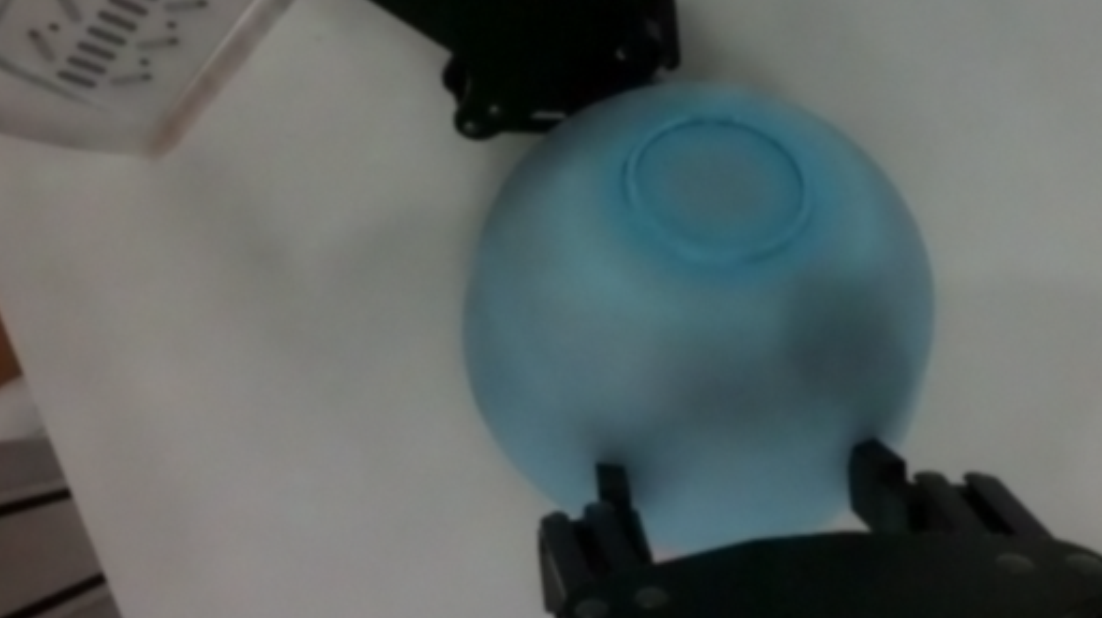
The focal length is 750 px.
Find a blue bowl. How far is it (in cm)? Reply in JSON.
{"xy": [737, 256], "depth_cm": 17.9}
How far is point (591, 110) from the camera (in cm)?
22.6
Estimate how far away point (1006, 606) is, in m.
0.11
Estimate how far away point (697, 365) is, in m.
0.17
